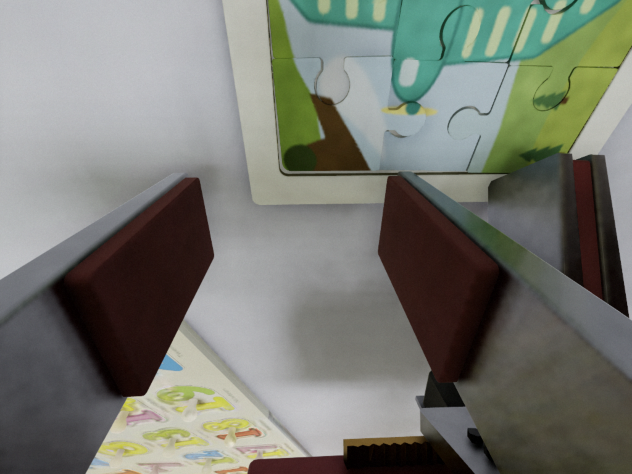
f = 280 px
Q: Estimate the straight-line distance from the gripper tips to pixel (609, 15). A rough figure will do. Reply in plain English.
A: Roughly 9 centimetres.
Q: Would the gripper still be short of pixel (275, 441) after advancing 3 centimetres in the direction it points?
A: yep
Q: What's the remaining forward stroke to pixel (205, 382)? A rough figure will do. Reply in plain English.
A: 4 centimetres or so.
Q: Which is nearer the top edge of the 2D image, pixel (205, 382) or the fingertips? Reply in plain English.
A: The fingertips are nearer the top of the 2D image than pixel (205, 382).
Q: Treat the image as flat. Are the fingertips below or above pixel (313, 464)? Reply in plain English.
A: In the image, the fingertips are above pixel (313, 464).
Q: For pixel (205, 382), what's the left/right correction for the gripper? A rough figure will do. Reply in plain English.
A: Maybe 6 centimetres to the left.
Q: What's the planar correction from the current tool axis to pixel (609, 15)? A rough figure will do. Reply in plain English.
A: The gripper should go 7 centimetres to the right and 5 centimetres up.
